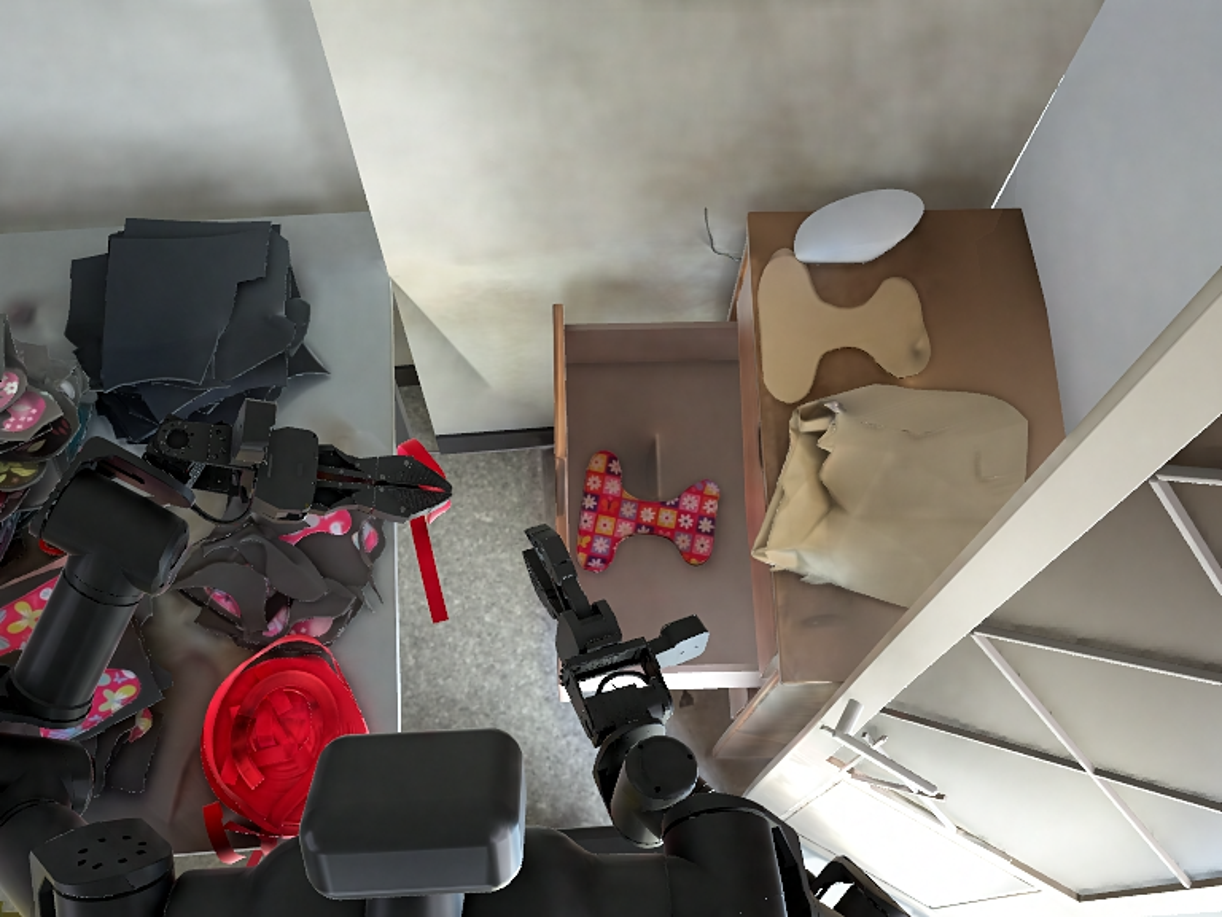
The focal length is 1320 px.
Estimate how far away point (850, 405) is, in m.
1.519
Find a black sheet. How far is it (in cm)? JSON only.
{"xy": [190, 309], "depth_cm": 165.2}
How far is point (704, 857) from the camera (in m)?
1.001
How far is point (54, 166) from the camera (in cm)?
174.3
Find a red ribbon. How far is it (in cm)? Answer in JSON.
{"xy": [266, 782], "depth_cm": 154.5}
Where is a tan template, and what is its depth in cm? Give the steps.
Pixel: (904, 352)
Endpoints: (759, 332), (917, 296)
Apparent size = √((917 - 759)² + (332 - 296)²) = 162 px
Physical size ≈ 20.3 cm
Depth = focal length · physical size / apparent size = 1320 · 20.3 / 162 = 165.4 cm
